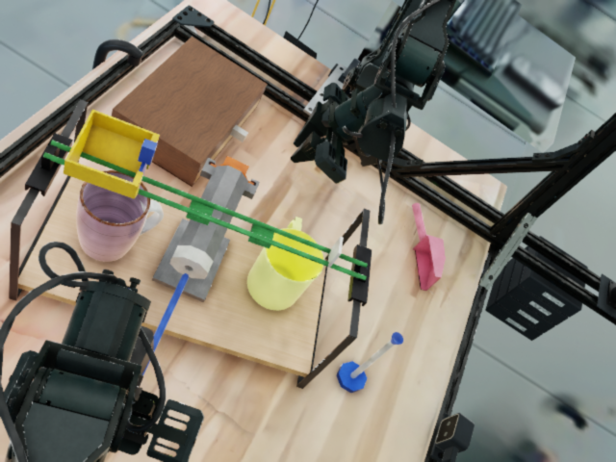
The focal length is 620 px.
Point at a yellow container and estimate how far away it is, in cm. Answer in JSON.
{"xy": [117, 154], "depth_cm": 72.4}
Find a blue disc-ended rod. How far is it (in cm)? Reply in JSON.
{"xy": [353, 379], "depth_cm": 91.5}
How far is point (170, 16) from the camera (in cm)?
121.2
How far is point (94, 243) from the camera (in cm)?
78.1
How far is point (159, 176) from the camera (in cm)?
99.3
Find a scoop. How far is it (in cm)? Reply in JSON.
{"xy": [431, 270], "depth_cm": 109.4}
